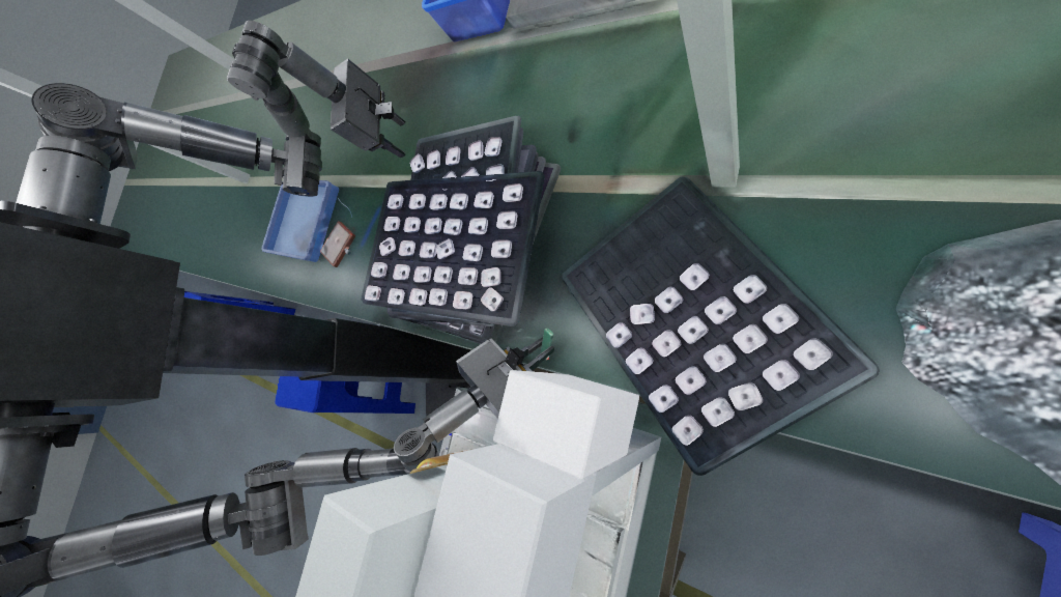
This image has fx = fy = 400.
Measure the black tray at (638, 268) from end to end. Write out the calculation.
Actual size ≈ 44.3 cm
Edge pixels: (642, 208), (789, 425)
Apparent size = √((789 - 642)² + (425 - 208)²) = 262 px
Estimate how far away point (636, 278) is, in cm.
76.0
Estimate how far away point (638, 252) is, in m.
0.768
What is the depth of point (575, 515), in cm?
41.1
